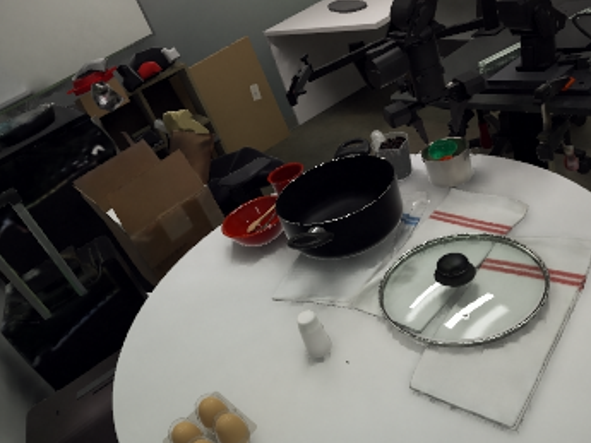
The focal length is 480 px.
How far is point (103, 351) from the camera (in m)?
1.59
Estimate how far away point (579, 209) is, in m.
0.78
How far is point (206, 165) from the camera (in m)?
1.34
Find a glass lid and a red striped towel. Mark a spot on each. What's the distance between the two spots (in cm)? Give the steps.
Glass lid: at (468, 307), depth ≈ 66.4 cm
Red striped towel: at (458, 375), depth ≈ 61.6 cm
Offset in the image plane ≈ 8.9 cm
Depth offset = 66.4 - 61.6 = 4.8 cm
Distance = √(offset in the image plane² + depth offset²) = √(8.9² + 4.8²) = 10.1 cm
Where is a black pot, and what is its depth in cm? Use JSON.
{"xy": [357, 187], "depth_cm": 104.6}
